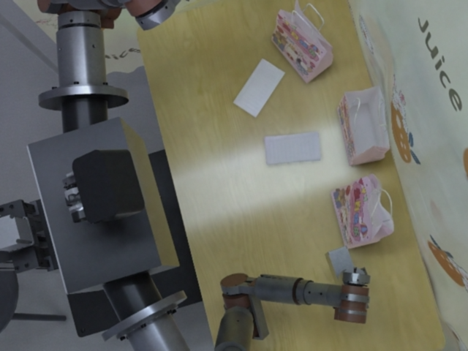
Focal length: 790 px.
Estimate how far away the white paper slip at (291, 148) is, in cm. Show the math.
Physical size: about 13.7 cm
Edge pixels: (265, 151), (319, 145)
Size in pixels = sqrt((319 - 265)^2 + (151 - 145)^2) = 54 px
Depth = focal length * physical size / size in pixels = 790 * 13.7 / 54 = 200.4 cm
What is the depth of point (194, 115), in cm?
202.8
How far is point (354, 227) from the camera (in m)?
1.82
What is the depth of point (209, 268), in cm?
198.0
